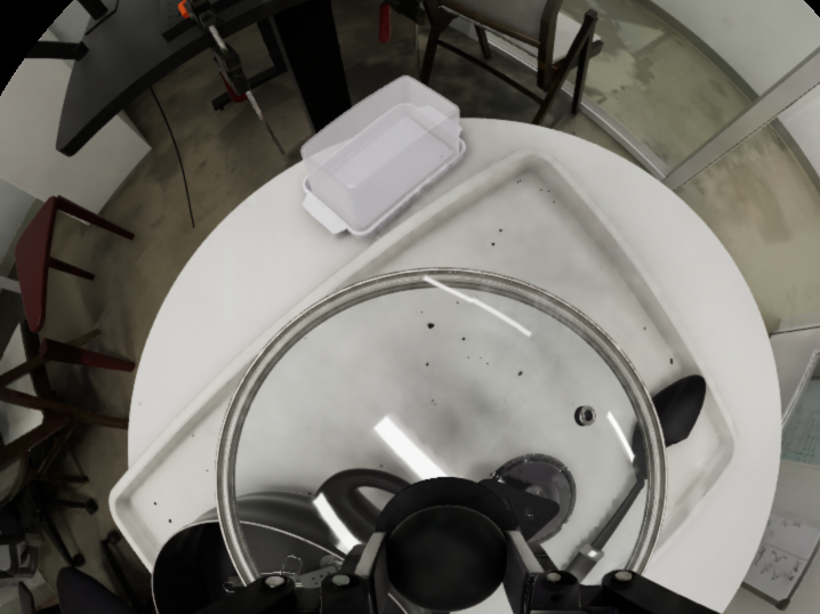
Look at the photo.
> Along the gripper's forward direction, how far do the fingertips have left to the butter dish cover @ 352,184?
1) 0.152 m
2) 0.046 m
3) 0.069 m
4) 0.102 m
4) 0.102 m
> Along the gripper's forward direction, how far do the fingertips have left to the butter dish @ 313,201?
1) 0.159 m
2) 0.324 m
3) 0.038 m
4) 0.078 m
1) 0.159 m
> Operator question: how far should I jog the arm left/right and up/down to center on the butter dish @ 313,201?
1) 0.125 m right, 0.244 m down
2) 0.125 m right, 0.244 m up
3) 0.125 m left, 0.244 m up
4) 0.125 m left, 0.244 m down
3) 0.125 m left, 0.244 m up
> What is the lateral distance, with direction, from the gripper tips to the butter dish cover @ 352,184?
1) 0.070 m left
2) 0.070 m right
1) 0.070 m left
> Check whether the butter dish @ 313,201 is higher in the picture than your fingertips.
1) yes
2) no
1) yes
